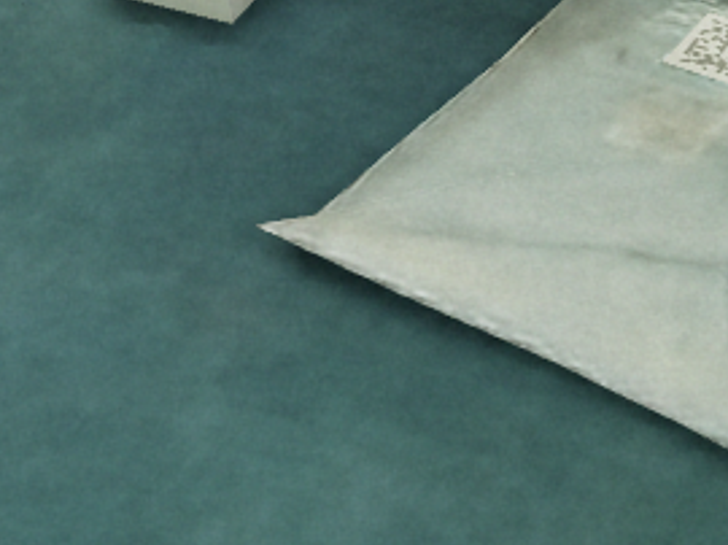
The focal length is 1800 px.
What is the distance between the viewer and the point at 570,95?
0.639 meters

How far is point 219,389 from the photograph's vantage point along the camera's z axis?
1.848 ft

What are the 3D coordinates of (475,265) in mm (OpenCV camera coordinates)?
(36, -2, 580)

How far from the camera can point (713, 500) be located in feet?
1.676

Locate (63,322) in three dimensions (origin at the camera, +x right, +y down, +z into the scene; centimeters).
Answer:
(-9.7, 1.6, 59.3)

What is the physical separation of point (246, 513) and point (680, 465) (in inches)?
5.01

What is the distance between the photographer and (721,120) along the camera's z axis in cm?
61.8

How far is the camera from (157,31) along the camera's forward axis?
0.710 metres

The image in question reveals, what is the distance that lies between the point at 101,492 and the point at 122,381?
4.5cm

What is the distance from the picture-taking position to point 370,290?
590mm

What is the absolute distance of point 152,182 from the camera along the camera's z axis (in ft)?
2.105

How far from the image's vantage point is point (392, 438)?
1.775 feet
